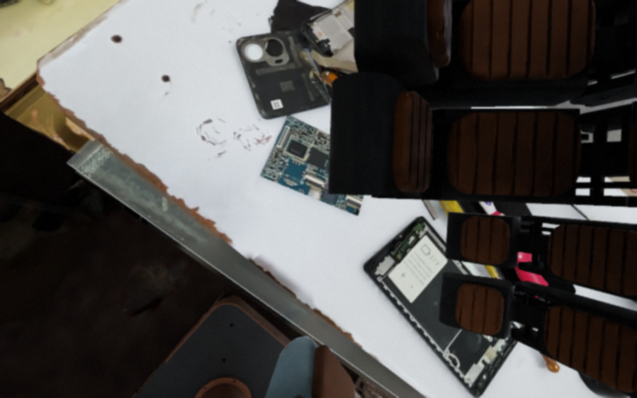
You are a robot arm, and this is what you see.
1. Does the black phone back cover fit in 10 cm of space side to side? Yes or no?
Yes.
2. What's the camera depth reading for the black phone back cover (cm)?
~26.2 cm.
